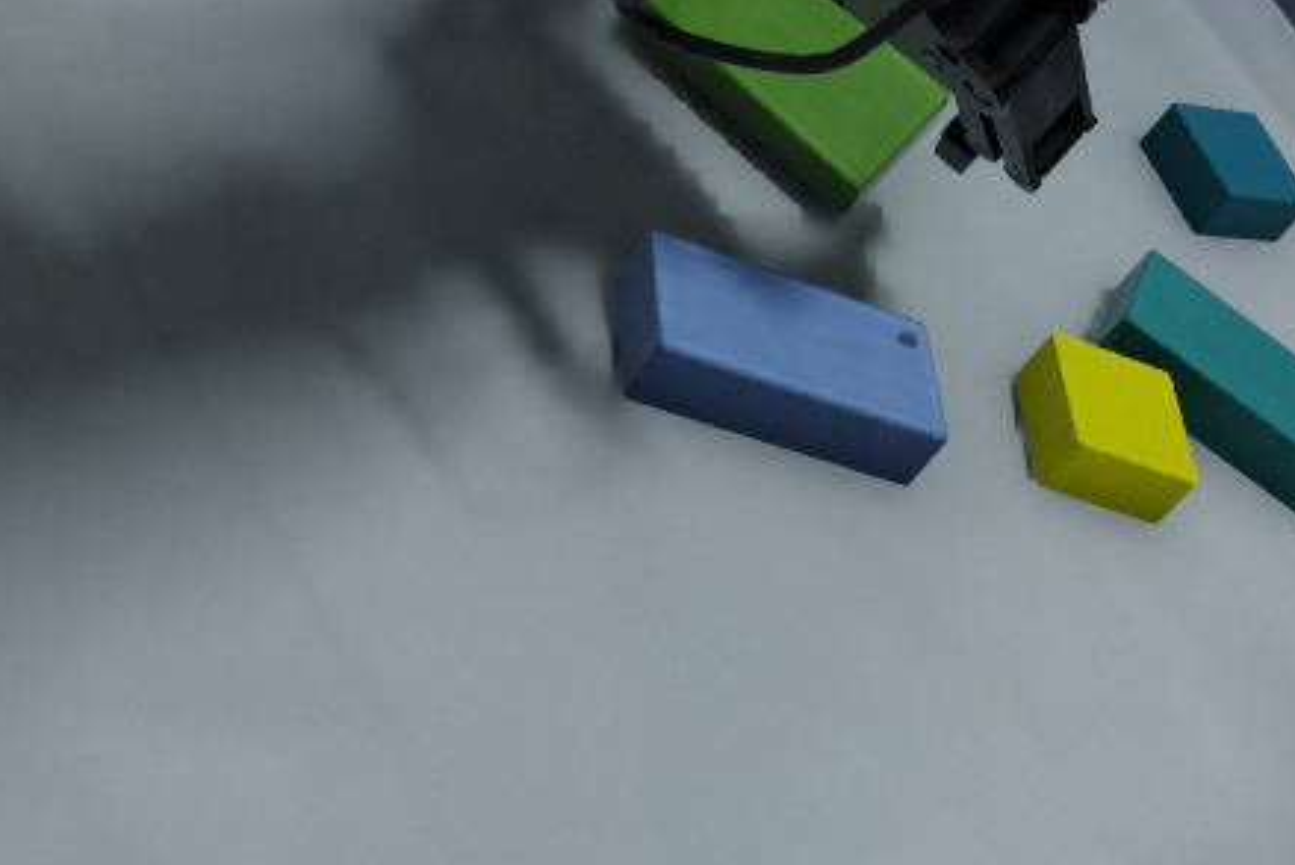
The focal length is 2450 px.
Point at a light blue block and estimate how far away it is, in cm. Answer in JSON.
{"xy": [747, 349], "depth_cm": 43.2}
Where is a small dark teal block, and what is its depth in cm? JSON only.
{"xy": [1249, 199], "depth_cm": 57.0}
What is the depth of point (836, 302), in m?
0.455
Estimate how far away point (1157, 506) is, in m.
0.485
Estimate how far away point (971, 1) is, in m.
0.405
